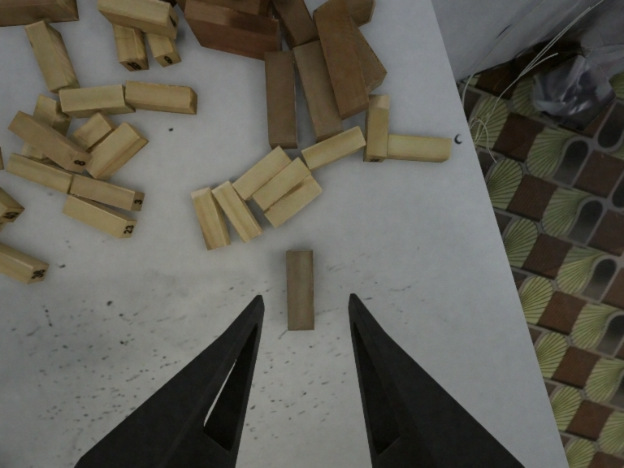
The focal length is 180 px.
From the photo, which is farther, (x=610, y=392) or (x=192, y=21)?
(x=610, y=392)

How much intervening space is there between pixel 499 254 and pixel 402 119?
0.147m

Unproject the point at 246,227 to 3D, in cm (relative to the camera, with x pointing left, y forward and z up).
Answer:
(5.4, 14.9, 0.6)

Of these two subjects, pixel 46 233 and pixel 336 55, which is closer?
pixel 336 55

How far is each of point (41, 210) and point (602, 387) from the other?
1.659 metres

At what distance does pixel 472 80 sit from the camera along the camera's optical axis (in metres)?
0.668

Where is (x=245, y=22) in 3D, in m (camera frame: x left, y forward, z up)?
(0.048, 0.130, 0.152)

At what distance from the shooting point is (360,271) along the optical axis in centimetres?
16.2

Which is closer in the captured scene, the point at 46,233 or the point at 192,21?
the point at 192,21

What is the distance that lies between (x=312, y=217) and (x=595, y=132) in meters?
1.248

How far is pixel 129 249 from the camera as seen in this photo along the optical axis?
0.159 m

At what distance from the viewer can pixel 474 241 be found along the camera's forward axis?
0.161 meters

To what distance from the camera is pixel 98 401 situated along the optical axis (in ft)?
0.547

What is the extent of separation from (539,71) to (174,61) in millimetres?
1185

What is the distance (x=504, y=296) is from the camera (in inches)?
6.43

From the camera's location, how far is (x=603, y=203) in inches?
27.39

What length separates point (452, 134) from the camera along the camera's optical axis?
0.156 meters

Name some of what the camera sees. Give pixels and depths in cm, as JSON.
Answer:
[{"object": "brown block", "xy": [301, 303], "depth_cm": 15.0}, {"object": "light block", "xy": [262, 199], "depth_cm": 14.8}]
